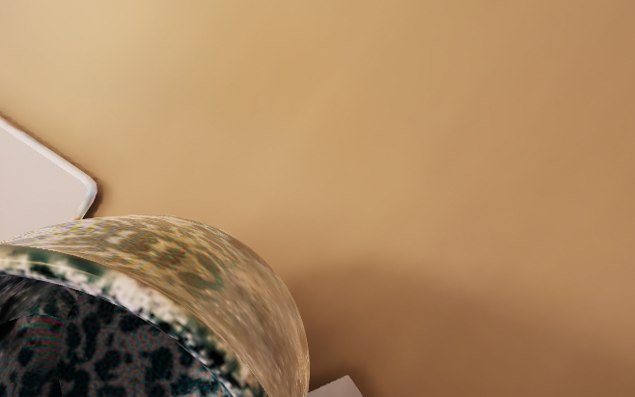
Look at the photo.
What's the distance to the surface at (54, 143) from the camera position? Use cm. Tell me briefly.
About 21.0 cm from the camera.
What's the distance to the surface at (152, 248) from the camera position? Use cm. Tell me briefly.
About 10.9 cm from the camera.
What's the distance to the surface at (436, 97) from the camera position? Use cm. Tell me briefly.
About 20.6 cm from the camera.
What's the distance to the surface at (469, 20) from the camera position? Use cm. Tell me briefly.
About 20.3 cm from the camera.
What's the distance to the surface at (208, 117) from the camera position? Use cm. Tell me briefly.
About 20.8 cm from the camera.
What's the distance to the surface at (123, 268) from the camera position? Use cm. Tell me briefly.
About 9.1 cm from the camera.
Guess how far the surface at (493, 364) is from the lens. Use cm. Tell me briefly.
Maybe 21.2 cm.
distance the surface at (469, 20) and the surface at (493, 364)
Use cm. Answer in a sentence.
They're about 11.2 cm apart.
